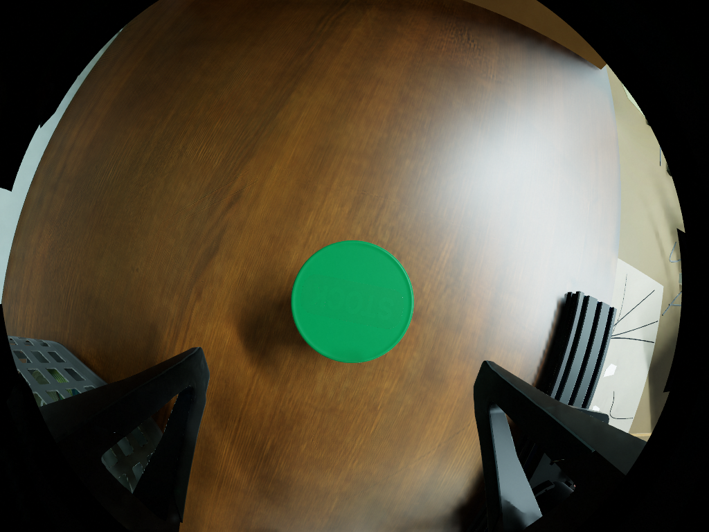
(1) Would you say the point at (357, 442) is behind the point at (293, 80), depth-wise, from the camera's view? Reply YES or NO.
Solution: NO
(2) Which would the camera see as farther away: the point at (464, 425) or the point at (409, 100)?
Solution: The point at (409, 100)
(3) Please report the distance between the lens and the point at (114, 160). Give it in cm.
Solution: 26.0 cm
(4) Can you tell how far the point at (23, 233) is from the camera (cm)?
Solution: 25.3 cm
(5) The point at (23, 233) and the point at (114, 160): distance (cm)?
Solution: 23.9 cm
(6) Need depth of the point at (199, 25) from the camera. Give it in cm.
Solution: 28.5 cm
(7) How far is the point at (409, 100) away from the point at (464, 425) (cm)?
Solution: 30.8 cm
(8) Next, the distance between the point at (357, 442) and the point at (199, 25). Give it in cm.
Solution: 54.3 cm
